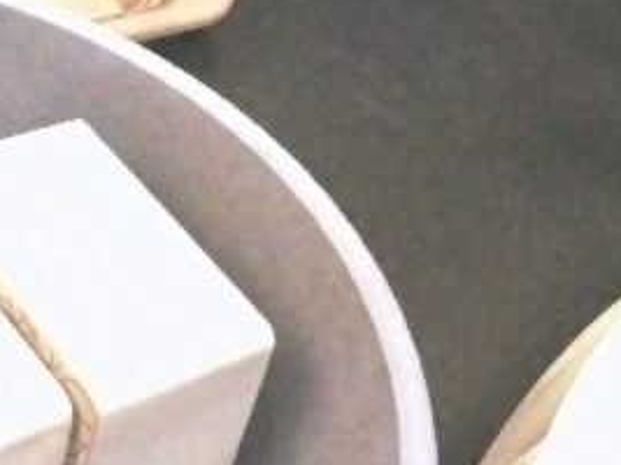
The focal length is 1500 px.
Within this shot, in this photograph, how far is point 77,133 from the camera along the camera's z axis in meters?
0.162

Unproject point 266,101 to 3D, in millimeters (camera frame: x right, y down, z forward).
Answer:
(-8, -23, 267)

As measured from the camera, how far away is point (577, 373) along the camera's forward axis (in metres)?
0.195

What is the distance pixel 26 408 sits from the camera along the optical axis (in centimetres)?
13.4

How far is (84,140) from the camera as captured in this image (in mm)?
161

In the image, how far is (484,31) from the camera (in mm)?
306

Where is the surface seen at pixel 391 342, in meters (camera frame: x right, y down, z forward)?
(0.008, 0.010, 0.144)

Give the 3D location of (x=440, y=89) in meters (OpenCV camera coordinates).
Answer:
(0.025, -0.027, 0.285)

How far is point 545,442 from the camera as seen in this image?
0.601 ft

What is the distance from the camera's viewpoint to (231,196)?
0.167 m

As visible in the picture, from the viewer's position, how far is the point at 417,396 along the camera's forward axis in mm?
140

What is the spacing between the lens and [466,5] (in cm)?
31.2

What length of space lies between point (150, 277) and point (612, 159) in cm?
15.3
